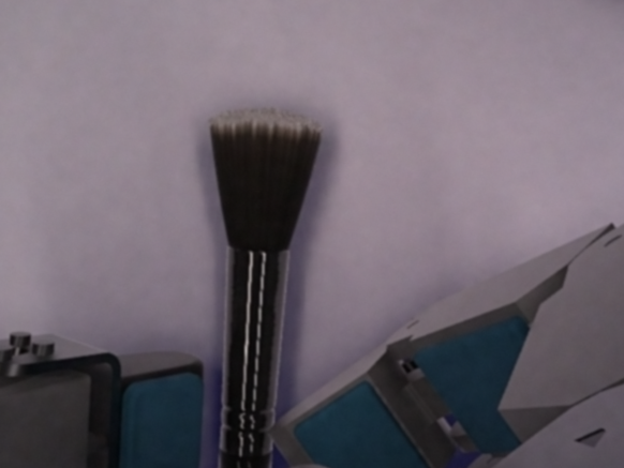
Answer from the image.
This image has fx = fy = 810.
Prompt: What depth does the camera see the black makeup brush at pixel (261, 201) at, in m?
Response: 0.167 m.

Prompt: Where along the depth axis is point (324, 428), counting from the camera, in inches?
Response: 6.2 in.

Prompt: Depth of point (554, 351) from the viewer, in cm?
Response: 8.6 cm.

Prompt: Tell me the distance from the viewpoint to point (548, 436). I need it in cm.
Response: 6.7 cm.

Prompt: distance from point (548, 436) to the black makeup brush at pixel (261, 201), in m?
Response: 0.108 m.

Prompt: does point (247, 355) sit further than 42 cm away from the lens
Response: No.

